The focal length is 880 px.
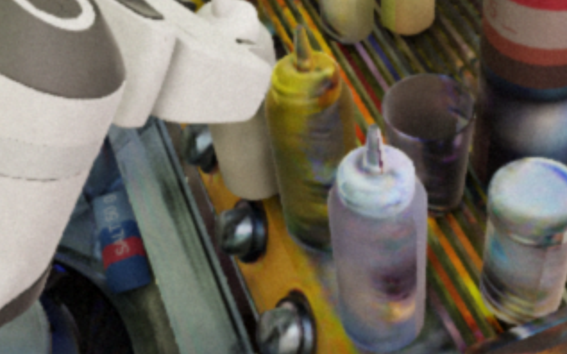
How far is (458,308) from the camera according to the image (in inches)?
25.98

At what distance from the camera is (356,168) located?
1.748 ft

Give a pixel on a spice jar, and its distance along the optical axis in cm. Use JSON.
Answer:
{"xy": [516, 258], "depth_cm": 57.8}

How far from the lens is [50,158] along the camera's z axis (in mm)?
395

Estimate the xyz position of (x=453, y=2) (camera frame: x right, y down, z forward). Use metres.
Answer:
(0.174, -0.178, 0.894)

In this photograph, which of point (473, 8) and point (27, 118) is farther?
point (473, 8)

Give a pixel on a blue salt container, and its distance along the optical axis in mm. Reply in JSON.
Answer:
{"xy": [117, 217], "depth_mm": 997}

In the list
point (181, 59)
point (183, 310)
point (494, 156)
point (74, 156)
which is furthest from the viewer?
point (183, 310)

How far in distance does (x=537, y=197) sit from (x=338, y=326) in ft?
0.64

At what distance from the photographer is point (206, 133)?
2.743ft

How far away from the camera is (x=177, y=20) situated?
54.5 cm

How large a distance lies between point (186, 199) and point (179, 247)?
64mm

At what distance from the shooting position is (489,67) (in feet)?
2.06

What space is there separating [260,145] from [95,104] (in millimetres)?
316

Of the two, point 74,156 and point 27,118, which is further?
point 74,156

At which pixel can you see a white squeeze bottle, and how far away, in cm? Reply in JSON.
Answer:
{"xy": [385, 193], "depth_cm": 52.2}

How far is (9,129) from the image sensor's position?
37.8cm

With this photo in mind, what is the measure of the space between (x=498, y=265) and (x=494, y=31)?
0.527 feet

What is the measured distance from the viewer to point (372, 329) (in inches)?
24.67

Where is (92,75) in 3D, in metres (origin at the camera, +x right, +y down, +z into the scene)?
(-0.085, -0.045, 0.389)
